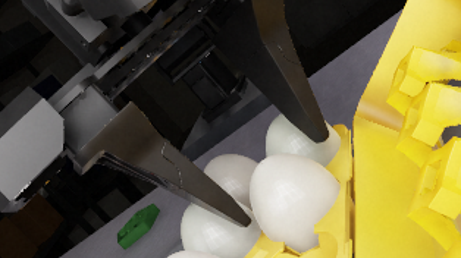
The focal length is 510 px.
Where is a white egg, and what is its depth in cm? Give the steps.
Pixel: (278, 201)
Endpoints: (273, 241), (305, 156)
Size in pixels = sqrt((305 - 273)^2 + (241 - 156)^2) = 91 px
True size: about 4.0 cm
Depth = focal length * true size / size in pixels = 510 * 4.0 / 91 = 22.4 cm
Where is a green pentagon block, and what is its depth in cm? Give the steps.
Pixel: (132, 232)
Endpoints: (119, 244), (157, 206)
Size in pixels = sqrt((157 - 119)^2 + (244 - 206)^2) = 54 px
True size: about 5.3 cm
Depth = focal length * true size / size in pixels = 510 * 5.3 / 54 = 50.1 cm
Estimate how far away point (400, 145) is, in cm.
17.3
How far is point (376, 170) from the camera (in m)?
0.22
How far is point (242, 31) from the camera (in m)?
0.22
